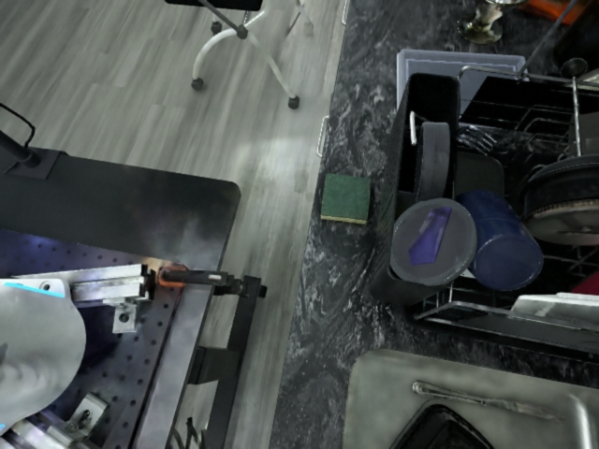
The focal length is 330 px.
| closest between the dark blue cup @ (518,253) and the office chair @ (223,4) | The dark blue cup. |
| the dark grey lid @ (437,175) depth | 12.2 inches. |
| true distance the office chair @ (223,4) to the dark grey lid @ (437,175) | 52.4 inches. |
| depth diff the point at (130,260) - the point at (65,321) | 4.2 inches. |
